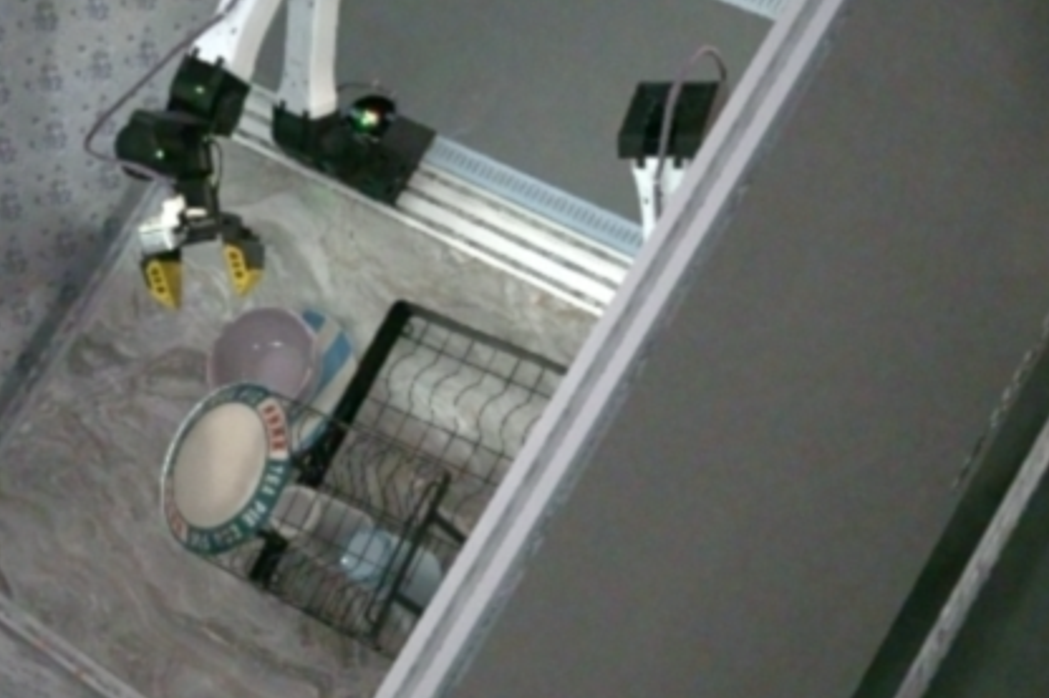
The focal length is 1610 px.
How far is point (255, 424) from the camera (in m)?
1.830
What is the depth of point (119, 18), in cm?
219.9
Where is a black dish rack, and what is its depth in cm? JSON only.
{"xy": [389, 333], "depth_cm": 206.3}
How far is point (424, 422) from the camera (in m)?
2.031
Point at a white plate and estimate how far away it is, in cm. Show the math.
Location: (243, 482)
Edge pixels: (186, 549), (267, 388)
Size in the image = √((267 - 186)² + (549 - 388)²) = 180 px
True size ≈ 19.9 cm
Depth = focal length · true size / size in the image = 1610 · 19.9 / 180 = 178.0 cm
